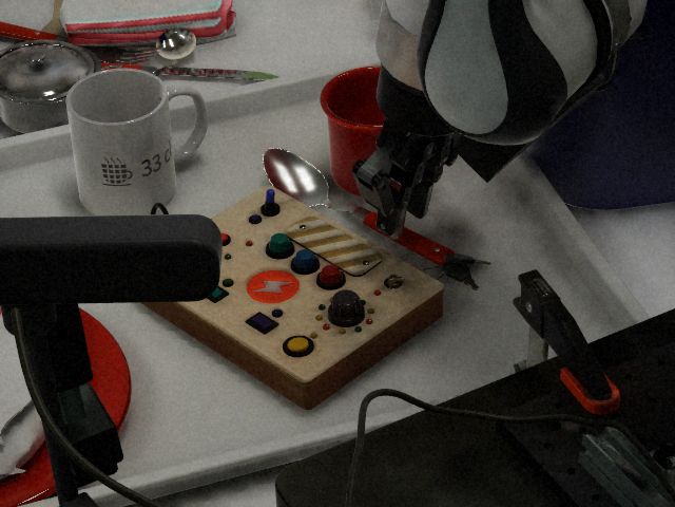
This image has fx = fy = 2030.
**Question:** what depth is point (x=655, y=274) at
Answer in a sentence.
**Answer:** The distance from the camera to point (x=655, y=274) comes out to 1.58m.

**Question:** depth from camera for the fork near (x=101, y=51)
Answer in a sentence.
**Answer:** Relative to the camera, the fork near (x=101, y=51) sits at a depth of 1.85m.

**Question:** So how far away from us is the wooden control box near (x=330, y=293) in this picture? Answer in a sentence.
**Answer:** The camera sees the wooden control box near (x=330, y=293) at a depth of 1.52m.

